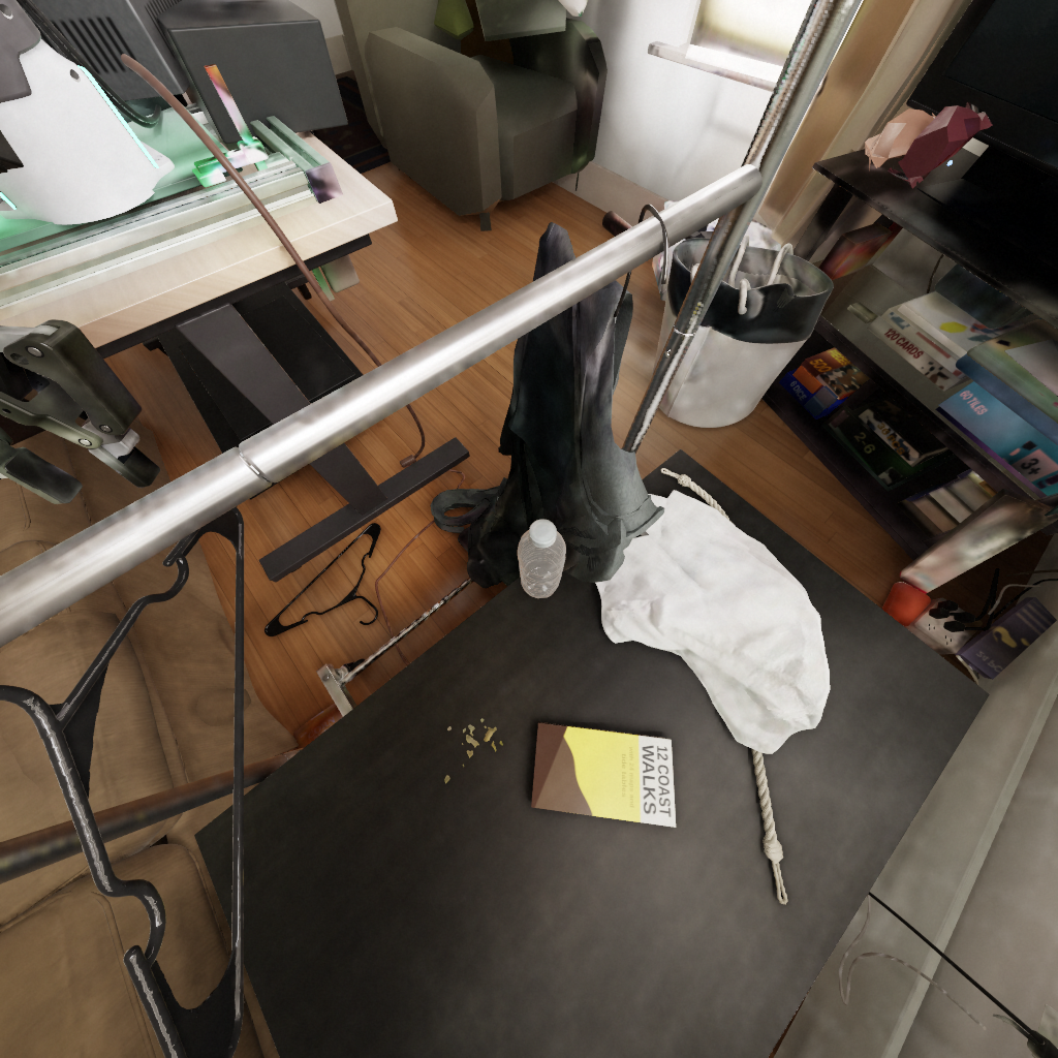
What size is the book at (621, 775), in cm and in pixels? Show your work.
Actual size ≈ 17.2 cm
Edges: (535, 765), (673, 782)
Apparent size = √((673 - 535)² + (782 - 765)²) = 139 px
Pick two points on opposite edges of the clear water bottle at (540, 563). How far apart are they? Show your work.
Actual size ≈ 5.5 cm
Edges: (518, 563), (564, 565)
Apparent size = √((564 - 518)² + (565 - 563)²) = 46 px
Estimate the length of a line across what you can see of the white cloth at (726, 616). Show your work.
Actual size ≈ 20.6 cm
Edges: (688, 665), (774, 557)
Apparent size = √((774 - 688)² + (665 - 557)²) = 138 px
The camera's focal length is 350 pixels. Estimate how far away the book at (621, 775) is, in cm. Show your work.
Distance from the camera = focal length · actual size / apparent size = 350 · 17.2 / 139 = 43.3 cm
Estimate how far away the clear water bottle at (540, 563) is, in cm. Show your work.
Distance from the camera = focal length · actual size / apparent size = 350 · 5.5 / 46 = 41.8 cm
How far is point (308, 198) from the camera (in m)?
0.482
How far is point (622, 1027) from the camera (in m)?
0.363
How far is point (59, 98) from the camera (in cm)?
34.6
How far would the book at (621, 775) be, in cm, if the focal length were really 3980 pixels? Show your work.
Distance from the camera = focal length · actual size / apparent size = 3980 · 17.2 / 139 = 492.5 cm
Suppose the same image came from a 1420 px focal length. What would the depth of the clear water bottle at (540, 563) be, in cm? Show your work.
Distance from the camera = focal length · actual size / apparent size = 1420 · 5.5 / 46 = 169.8 cm
